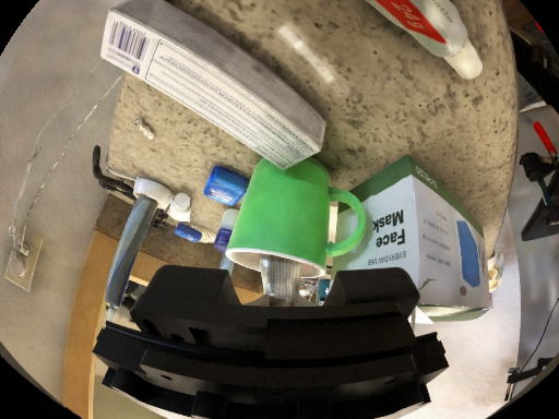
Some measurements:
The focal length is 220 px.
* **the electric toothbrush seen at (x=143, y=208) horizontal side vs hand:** left
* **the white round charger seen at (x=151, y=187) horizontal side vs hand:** left
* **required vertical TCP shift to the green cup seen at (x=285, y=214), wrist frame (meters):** up: 0.062
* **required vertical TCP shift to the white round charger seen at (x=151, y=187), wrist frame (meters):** up: 0.038
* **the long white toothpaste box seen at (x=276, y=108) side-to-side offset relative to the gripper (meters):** left: 0.003
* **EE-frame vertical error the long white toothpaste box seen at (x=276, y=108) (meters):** up: 0.127
